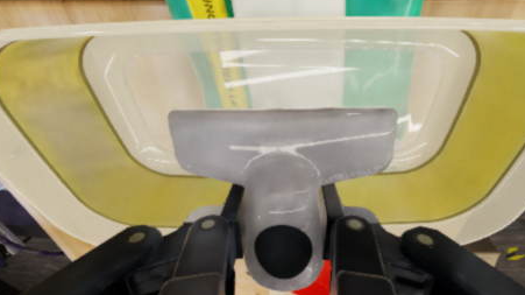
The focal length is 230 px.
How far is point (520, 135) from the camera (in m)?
0.108
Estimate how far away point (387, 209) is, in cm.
14.8
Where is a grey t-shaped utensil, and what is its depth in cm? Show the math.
Location: (290, 175)
Opposite edges: (282, 108), (284, 291)
Apparent span = √((284 - 282)² + (291 - 108)²) = 183 px
Real span ≈ 6.9 cm
Depth = focal length · real span / apparent span = 230 · 6.9 / 183 = 8.7 cm
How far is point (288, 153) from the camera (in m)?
0.085
